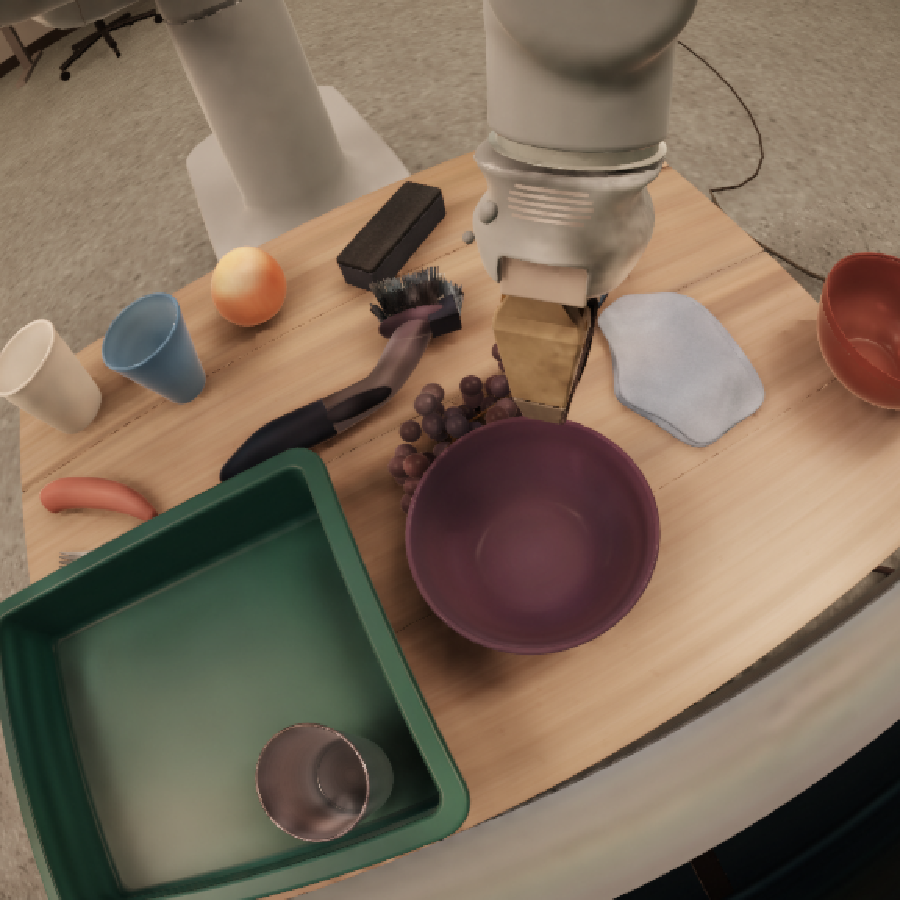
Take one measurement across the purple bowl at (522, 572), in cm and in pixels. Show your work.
Physical size ≈ 15.7 cm
Opposite edges: (406, 523), (659, 549)
Size in pixels = √((659 − 406)² + (549 − 523)²) = 254 px
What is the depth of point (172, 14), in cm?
52.4
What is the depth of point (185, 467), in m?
0.488
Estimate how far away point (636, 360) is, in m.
0.486
